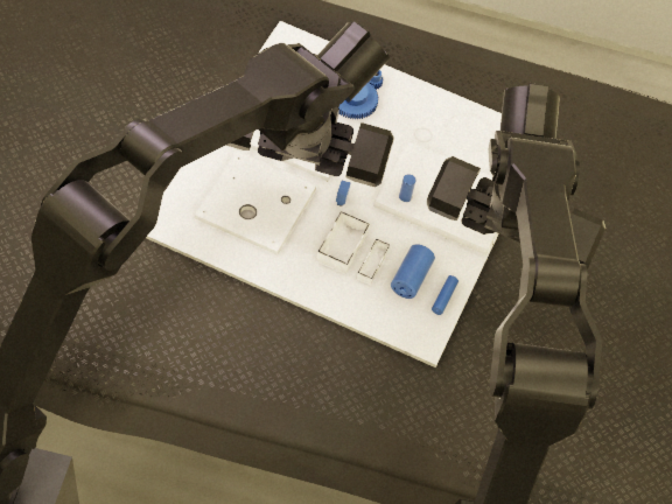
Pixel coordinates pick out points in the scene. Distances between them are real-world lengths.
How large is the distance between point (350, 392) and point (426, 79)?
47.6 cm

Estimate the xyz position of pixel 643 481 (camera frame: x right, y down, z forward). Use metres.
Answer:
(0.340, 0.254, 1.451)

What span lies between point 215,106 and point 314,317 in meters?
0.397

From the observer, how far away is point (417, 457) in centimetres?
144.3

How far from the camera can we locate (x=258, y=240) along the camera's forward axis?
5.094 feet

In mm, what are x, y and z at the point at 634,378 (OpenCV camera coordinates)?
(346, 147, 1521)

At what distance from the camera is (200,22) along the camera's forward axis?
1750 mm

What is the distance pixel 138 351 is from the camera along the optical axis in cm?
147.6

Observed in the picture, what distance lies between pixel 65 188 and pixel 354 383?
469mm

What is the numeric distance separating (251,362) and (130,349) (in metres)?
0.135

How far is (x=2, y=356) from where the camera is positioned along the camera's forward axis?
1.217m

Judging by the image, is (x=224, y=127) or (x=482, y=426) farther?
(x=482, y=426)

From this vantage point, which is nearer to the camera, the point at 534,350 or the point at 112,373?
the point at 534,350

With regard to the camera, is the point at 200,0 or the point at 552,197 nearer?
the point at 552,197

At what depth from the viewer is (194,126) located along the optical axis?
1.167 meters

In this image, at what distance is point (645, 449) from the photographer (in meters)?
1.473

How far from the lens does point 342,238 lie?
1576 millimetres
